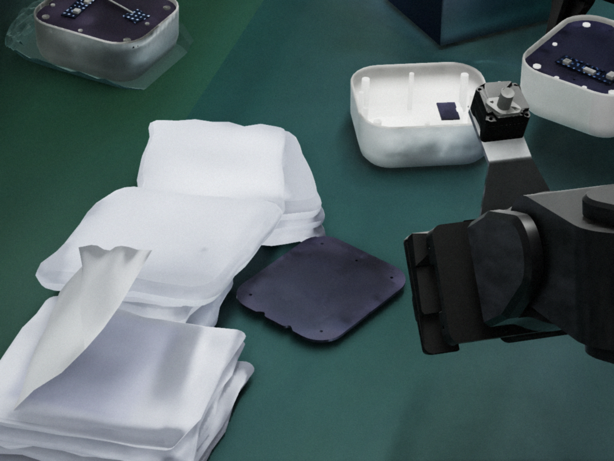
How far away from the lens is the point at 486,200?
102.9cm

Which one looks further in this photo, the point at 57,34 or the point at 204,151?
the point at 57,34

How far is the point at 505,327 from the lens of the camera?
102.3cm

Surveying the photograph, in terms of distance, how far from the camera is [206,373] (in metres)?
1.132

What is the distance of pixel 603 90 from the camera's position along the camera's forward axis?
52.10 inches

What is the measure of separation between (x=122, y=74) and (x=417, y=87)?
9.15 inches

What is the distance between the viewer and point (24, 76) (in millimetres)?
1501

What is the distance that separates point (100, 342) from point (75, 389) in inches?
1.76

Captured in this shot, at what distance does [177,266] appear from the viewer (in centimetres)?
120.2

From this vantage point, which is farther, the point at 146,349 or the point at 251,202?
the point at 251,202

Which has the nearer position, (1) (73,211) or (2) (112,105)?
(1) (73,211)

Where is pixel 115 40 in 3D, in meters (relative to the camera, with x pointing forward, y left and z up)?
(1.476, 0.150, 0.148)

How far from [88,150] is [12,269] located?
155 millimetres

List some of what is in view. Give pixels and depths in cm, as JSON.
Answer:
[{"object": "white housing", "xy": [431, 127], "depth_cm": 136.9}, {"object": "dark purple cover", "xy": [311, 275], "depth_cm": 127.3}, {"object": "small circuit board", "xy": [590, 68], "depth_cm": 133.8}]

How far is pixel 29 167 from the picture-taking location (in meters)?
1.395

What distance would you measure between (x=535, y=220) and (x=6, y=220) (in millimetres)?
521

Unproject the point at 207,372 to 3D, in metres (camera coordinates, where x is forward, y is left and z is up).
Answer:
(1.132, 0.060, -0.085)

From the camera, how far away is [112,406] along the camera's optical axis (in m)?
1.104
